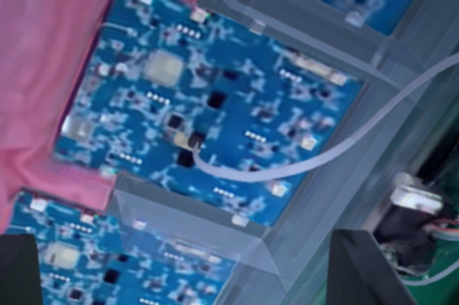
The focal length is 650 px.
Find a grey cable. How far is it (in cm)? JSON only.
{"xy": [456, 58], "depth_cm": 31.1}
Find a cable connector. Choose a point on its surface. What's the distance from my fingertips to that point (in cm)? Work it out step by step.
Where the fingertips would meet: pixel (184, 270), depth: about 12.4 cm
Cable connector: pixel (185, 142), depth: about 36.3 cm
Ahead = object depth - fingertip depth = 36.3 - 12.4 = 23.9 cm
Right of the fingertips: about -0.6 cm
Down from the fingertips: about -5.4 cm
Distance = sqrt(ahead^2 + right^2 + down^2) = sqrt(23.9^2 + (-0.6)^2 + (-5.4)^2) = 24.5 cm
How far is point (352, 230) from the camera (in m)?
0.11
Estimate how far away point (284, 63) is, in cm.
35.1
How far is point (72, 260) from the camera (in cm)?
40.5
